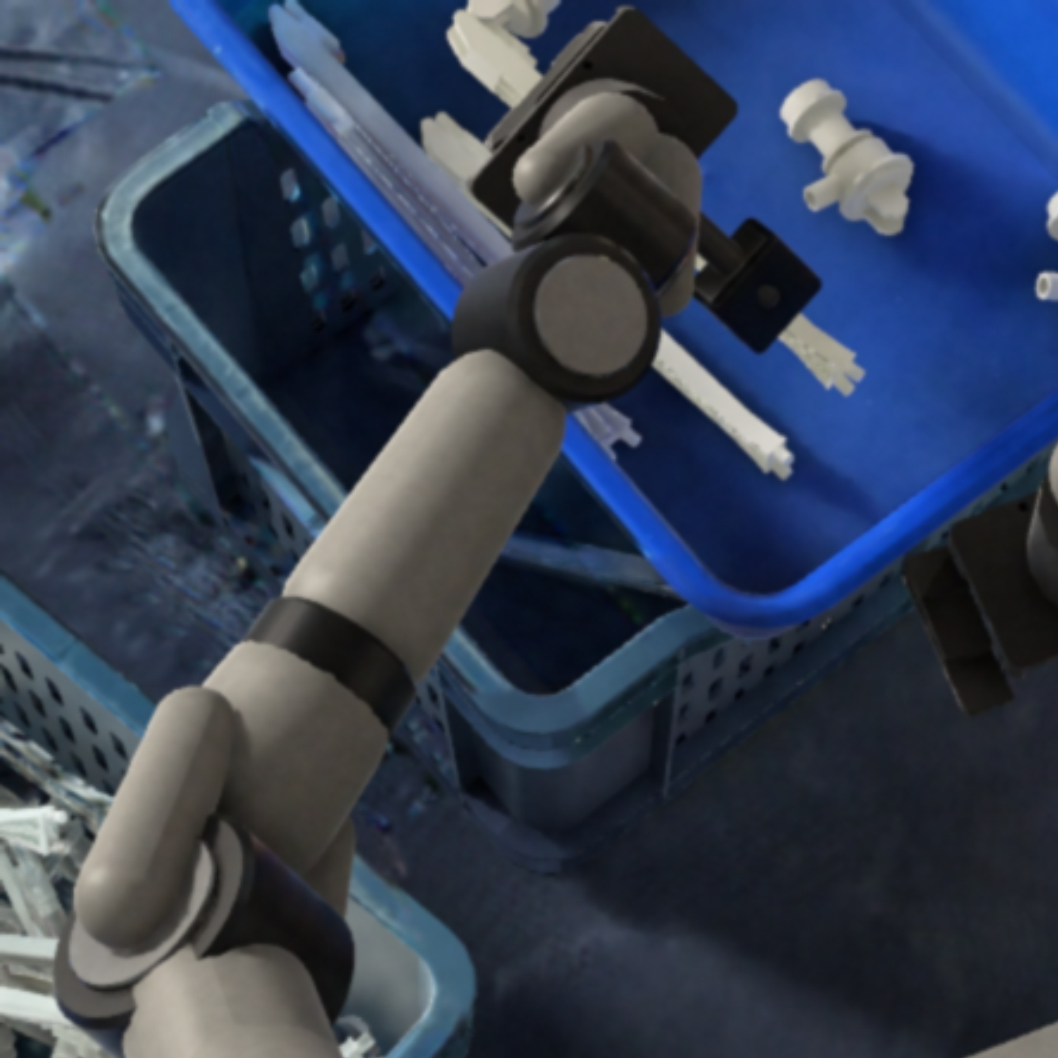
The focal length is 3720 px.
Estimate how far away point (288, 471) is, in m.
1.65
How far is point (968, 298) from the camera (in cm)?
170.1
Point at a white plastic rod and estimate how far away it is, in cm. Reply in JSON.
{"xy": [674, 355], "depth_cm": 167.1}
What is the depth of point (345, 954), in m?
1.28
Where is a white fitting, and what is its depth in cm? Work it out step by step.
Position in the image: (816, 120)
Opposite edges: (782, 108), (903, 225)
Size in the image = √((903 − 782)² + (225 − 108)²) = 168 px
Real size ≈ 8.0 cm
Depth = focal length × real size ÷ size in the image = 3720 × 8.0 ÷ 168 = 177.1 cm
